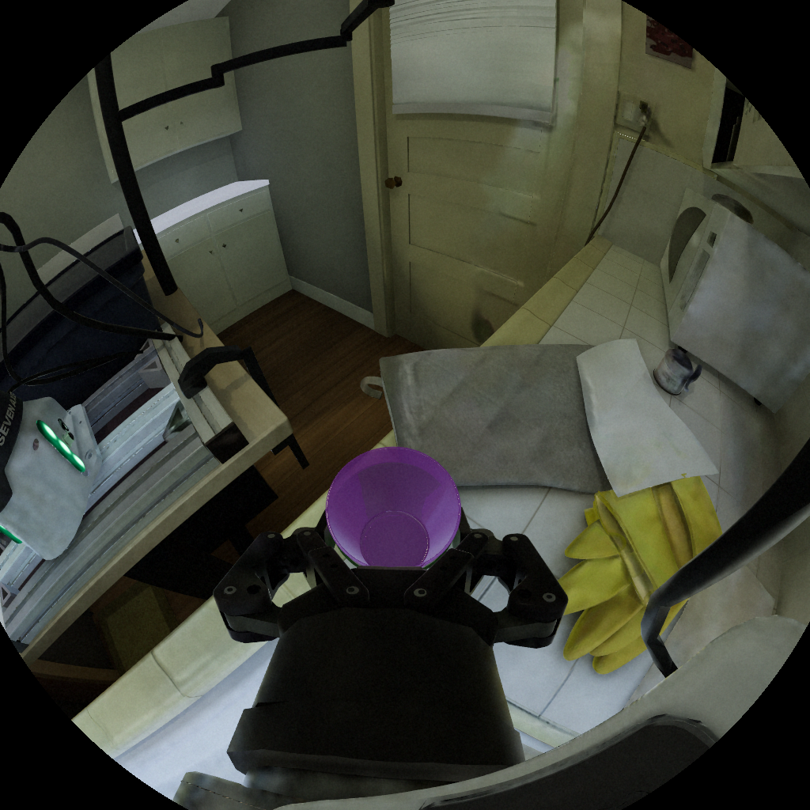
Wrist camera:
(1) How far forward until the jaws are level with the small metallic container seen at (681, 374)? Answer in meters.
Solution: 0.126 m
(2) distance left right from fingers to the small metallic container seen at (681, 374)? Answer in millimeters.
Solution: Right by 387 mm
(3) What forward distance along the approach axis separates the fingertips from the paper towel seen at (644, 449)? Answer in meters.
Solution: 0.036 m
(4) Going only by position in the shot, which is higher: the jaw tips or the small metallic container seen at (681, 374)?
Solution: The small metallic container seen at (681, 374)
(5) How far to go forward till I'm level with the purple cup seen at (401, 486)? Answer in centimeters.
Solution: 2.0 cm
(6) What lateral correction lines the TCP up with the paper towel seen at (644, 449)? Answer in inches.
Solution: Right by 9.2 in
